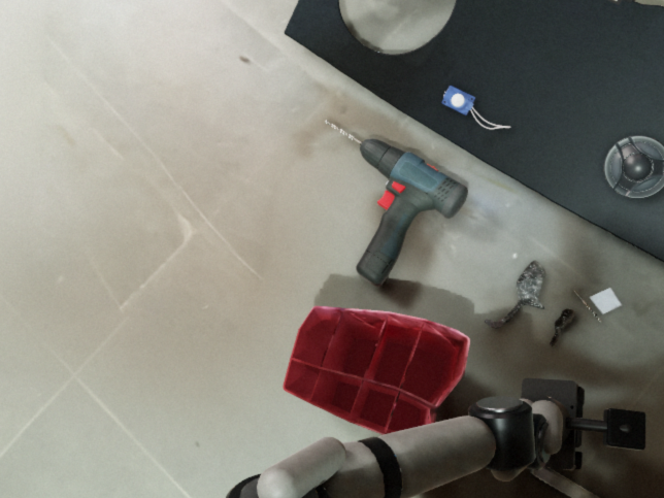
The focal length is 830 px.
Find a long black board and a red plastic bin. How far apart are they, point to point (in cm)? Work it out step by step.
Long black board: pixel (629, 71), depth ≈ 111.8 cm
Red plastic bin: pixel (365, 357), depth ≈ 116.1 cm
Offset across the image ≈ 52.5 cm
Depth offset = 116.1 - 111.8 = 4.3 cm
Straight-line distance = √(offset across the image² + depth offset²) = √(52.5² + 4.3²) = 52.7 cm
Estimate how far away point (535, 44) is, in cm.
116.1
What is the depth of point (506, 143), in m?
1.19
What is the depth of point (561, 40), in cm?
114.8
